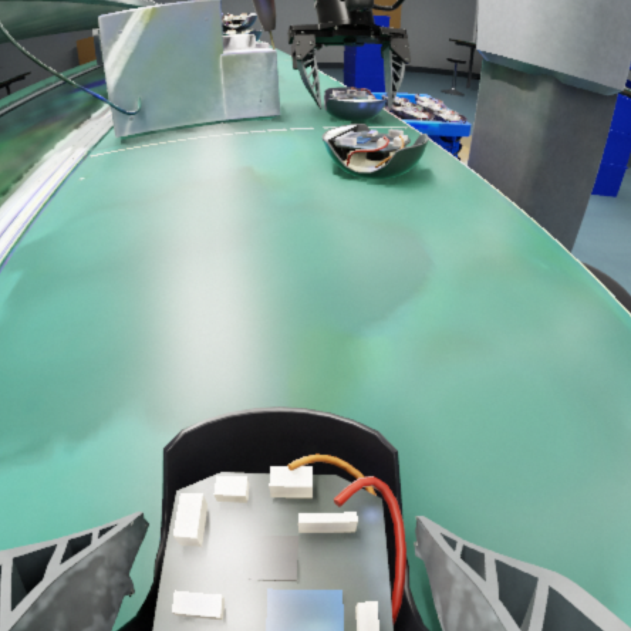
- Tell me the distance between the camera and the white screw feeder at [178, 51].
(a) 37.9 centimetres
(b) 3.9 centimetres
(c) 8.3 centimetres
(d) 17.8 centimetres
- a
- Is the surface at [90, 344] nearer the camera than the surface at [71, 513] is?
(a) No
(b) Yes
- a
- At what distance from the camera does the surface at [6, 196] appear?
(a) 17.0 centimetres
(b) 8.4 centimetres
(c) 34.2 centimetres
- c
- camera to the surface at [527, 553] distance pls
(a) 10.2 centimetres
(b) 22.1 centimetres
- a
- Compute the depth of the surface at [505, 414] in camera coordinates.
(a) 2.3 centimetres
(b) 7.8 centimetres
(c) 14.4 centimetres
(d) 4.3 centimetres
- c
